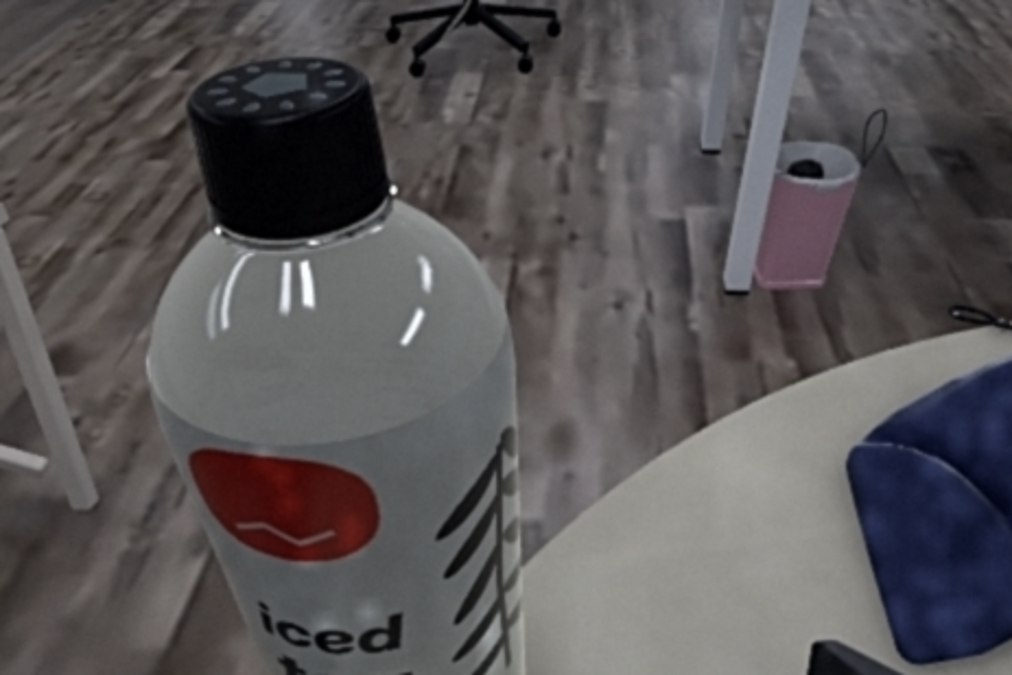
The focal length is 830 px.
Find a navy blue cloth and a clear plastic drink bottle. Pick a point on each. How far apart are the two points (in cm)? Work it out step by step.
Navy blue cloth: at (919, 475), depth ≈ 34.2 cm
Clear plastic drink bottle: at (361, 510), depth ≈ 14.9 cm
Gap in the image plane ≈ 20.0 cm
Depth gap = 34.2 - 14.9 = 19.3 cm
Distance = √(gap in the image plane² + depth gap²) = √(20.0² + 19.3²) = 27.8 cm
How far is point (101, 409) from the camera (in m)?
1.560
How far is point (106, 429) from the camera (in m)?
1.520
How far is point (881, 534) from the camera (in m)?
0.337
